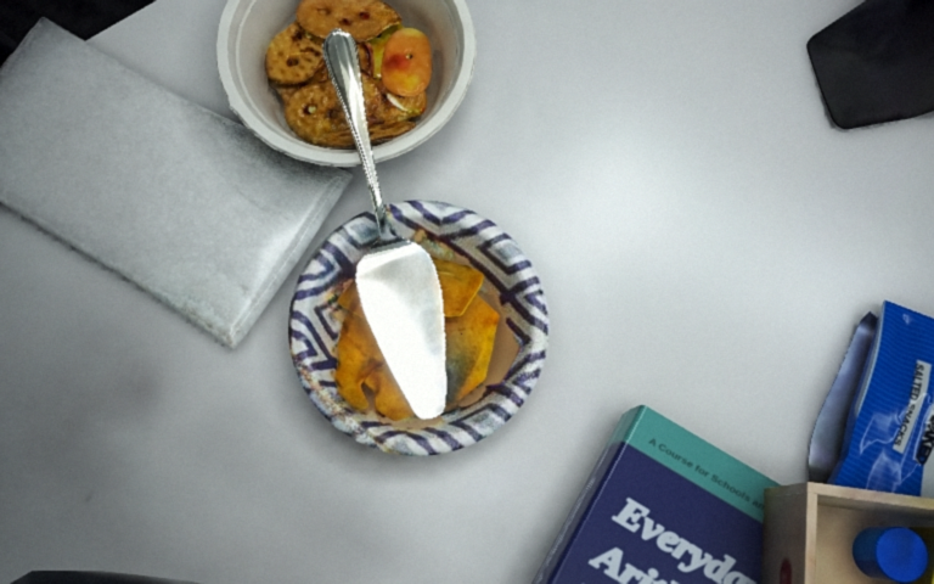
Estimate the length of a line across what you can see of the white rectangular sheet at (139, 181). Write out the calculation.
Real span: about 11.6 cm
Opposite edges: (91, 257), (190, 101)
Span in the image = sqrt((190 - 91)^2 + (257 - 101)^2) = 185 px
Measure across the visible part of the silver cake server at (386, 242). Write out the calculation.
Real span: about 22.9 cm
Opposite edges: (333, 29), (431, 418)
Span in the image = sqrt((431 - 333)^2 + (418 - 29)^2) = 401 px
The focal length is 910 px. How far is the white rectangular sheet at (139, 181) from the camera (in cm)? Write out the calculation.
Distance = focal length * real span / span in the image = 910 * 11.6 / 185 = 57.1 cm
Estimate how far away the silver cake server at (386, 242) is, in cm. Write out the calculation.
Distance = focal length * real span / span in the image = 910 * 22.9 / 401 = 52.0 cm
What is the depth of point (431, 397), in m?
0.54
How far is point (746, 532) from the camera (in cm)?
50.1
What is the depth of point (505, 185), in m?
0.59
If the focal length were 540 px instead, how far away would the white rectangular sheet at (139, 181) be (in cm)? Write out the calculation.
Distance = focal length * real span / span in the image = 540 * 11.6 / 185 = 33.9 cm
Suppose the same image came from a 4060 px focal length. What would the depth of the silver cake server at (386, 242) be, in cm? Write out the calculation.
Distance = focal length * real span / span in the image = 4060 * 22.9 / 401 = 231.9 cm
